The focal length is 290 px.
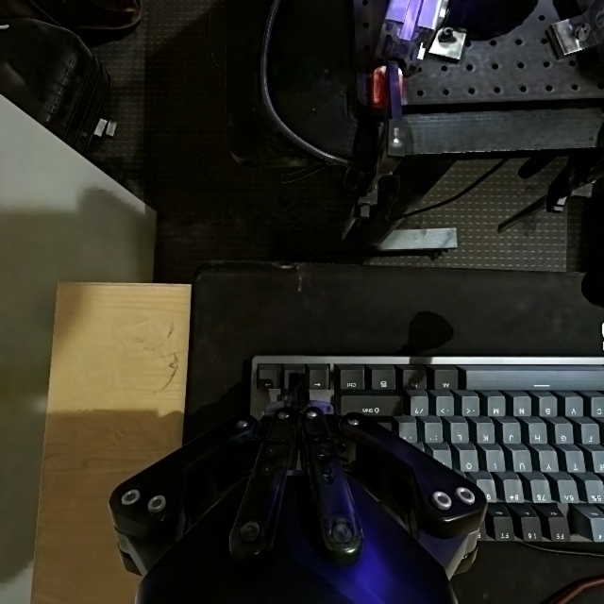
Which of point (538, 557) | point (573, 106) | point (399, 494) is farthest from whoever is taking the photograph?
point (573, 106)

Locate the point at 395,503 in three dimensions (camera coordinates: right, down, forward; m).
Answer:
(0.037, 0.080, 0.114)

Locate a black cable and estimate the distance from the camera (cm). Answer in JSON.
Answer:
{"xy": [582, 552], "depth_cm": 22.9}

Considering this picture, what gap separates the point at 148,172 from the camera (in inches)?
42.31

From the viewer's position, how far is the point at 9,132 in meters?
0.54

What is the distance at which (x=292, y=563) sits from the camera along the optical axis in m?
0.08

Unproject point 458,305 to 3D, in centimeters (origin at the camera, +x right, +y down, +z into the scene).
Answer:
(13.6, 0.3, 25.0)

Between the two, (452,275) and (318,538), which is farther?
(452,275)

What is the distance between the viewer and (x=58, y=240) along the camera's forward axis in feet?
2.12

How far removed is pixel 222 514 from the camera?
0.09 m

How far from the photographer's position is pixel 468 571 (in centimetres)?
23.3

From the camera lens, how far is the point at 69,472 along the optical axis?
24.8 centimetres

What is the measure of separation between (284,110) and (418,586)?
14.16 inches

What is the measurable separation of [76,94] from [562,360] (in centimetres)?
142.9

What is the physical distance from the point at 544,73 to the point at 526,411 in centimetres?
32.6

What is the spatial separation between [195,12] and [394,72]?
1.34 metres

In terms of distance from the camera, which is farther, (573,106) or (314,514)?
(573,106)

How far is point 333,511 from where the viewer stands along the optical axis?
0.280 feet
